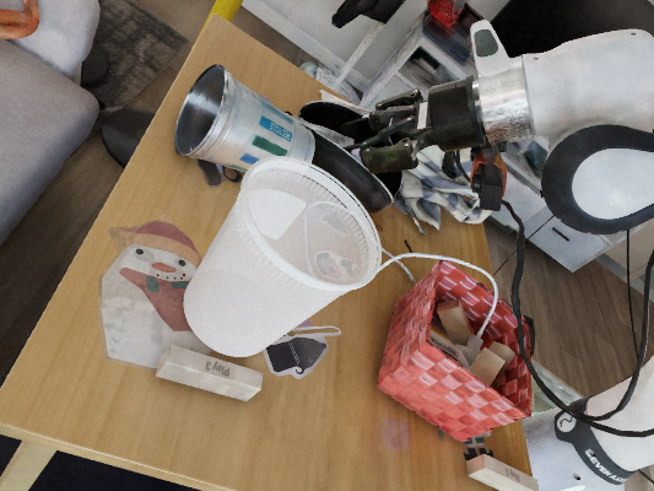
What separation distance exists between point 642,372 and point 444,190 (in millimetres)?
373

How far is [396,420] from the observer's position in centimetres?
50.1

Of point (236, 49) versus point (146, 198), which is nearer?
point (146, 198)

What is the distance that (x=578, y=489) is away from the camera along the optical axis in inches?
29.53

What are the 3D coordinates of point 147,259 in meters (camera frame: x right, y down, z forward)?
(-0.150, 0.012, 0.448)

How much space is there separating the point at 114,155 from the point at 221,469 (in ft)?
5.036

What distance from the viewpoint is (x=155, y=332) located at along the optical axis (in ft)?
1.357

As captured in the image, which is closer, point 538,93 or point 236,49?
point 538,93

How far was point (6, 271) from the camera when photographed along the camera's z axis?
1330 millimetres

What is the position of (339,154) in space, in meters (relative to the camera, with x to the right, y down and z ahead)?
(0.014, -0.104, 0.604)

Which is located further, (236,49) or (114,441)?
(236,49)

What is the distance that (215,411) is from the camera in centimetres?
40.4

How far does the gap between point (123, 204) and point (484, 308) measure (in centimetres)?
38.2

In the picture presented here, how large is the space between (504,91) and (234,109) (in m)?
0.271

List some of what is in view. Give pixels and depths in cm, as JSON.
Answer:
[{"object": "plastic container", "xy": [288, 235], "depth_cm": 45.9}, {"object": "small wooden stacking block", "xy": [497, 479], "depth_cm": 50.7}]

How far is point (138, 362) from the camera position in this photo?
0.392m

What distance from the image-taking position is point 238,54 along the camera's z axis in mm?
716

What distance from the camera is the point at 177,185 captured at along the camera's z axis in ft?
1.690
